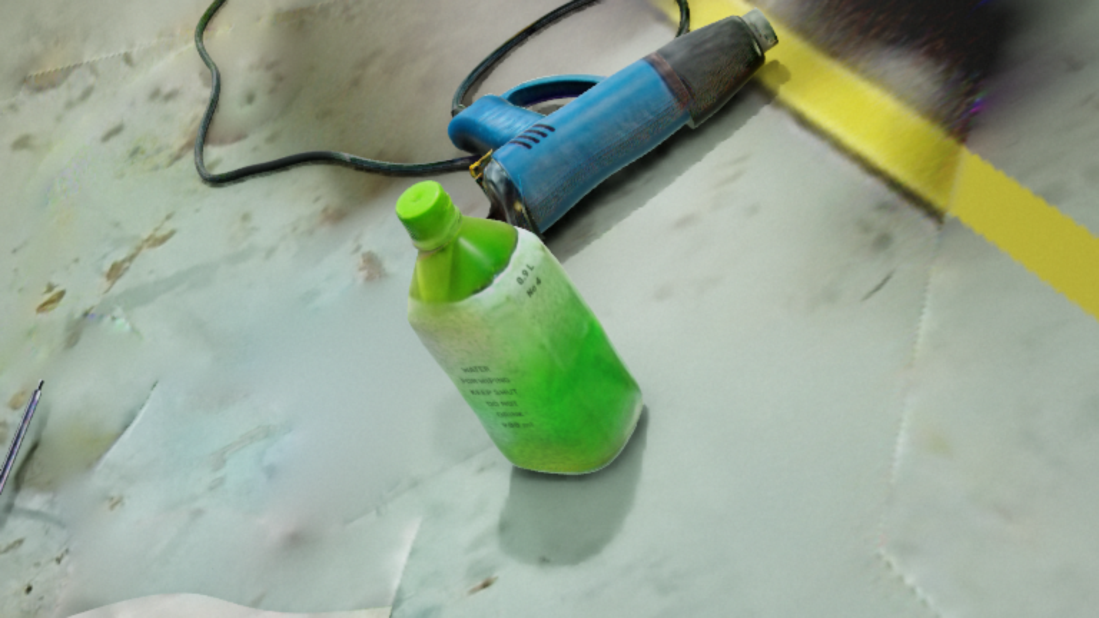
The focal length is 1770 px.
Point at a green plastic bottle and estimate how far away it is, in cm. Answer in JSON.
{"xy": [543, 415], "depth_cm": 106.9}
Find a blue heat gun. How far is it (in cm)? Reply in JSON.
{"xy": [543, 172], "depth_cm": 125.3}
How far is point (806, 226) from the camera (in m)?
1.174
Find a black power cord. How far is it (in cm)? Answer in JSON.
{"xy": [444, 166], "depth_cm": 142.2}
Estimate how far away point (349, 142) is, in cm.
153.2
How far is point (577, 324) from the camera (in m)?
1.056
